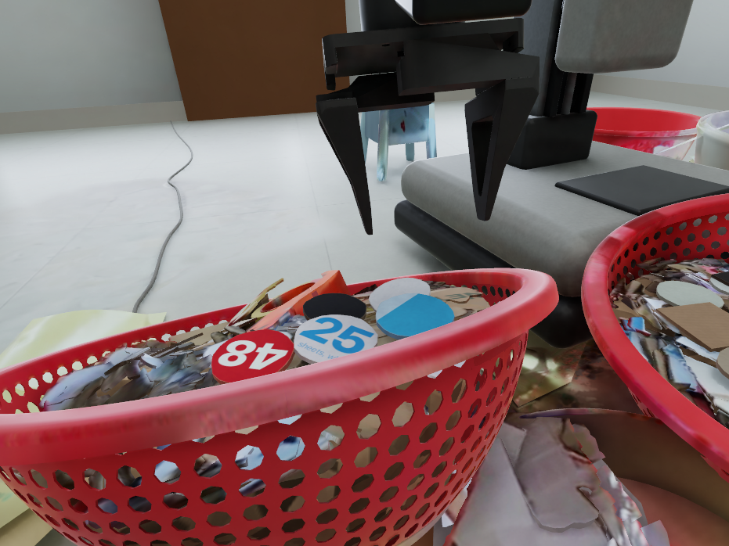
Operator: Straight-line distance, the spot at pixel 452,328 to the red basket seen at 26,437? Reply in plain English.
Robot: 167 millimetres
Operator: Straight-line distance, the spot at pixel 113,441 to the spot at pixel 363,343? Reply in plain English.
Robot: 168 millimetres
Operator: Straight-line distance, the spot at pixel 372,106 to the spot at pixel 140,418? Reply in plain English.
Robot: 206 millimetres
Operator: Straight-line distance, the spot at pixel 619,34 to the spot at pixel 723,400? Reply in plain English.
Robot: 489 millimetres
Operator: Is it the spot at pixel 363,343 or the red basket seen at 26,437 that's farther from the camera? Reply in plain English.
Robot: It's the spot at pixel 363,343.
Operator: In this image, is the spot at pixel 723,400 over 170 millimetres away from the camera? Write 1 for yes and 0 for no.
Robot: 1
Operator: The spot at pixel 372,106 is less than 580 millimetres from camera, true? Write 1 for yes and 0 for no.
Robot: 1
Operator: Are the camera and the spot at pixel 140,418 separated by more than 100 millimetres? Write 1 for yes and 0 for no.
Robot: 1
